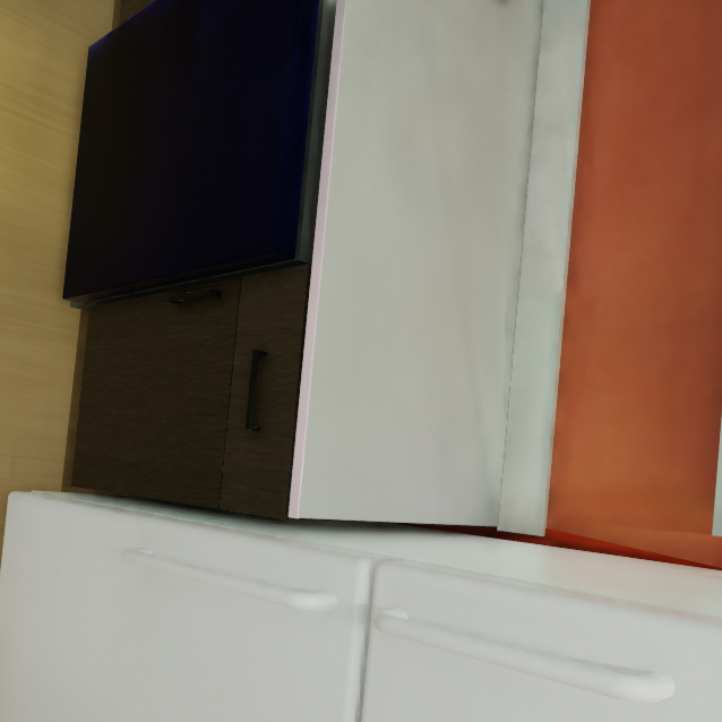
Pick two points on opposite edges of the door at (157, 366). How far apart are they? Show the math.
Real span ~ 42.0 cm
Edges: (145, 497), (165, 292)
Apparent span = sqrt((165 - 145)**2 + (497 - 292)**2) = 206 px
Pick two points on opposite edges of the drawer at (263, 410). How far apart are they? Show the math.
Real span ~ 41.9 cm
Edges: (255, 514), (274, 270)
Apparent span = sqrt((274 - 255)**2 + (514 - 270)**2) = 245 px
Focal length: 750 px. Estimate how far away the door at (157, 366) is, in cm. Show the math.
Distance from the camera = focal length * real span / apparent span = 750 * 42.0 / 206 = 152.9 cm
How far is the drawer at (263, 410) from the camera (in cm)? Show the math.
Distance from the camera = focal length * real span / apparent span = 750 * 41.9 / 245 = 128.3 cm
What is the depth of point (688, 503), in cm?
136.6
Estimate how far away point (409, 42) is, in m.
1.342
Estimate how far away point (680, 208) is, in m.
1.422
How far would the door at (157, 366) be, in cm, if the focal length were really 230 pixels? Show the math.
Distance from the camera = focal length * real span / apparent span = 230 * 42.0 / 206 = 46.9 cm
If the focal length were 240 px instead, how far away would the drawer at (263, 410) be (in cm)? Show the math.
Distance from the camera = focal length * real span / apparent span = 240 * 41.9 / 245 = 41.0 cm
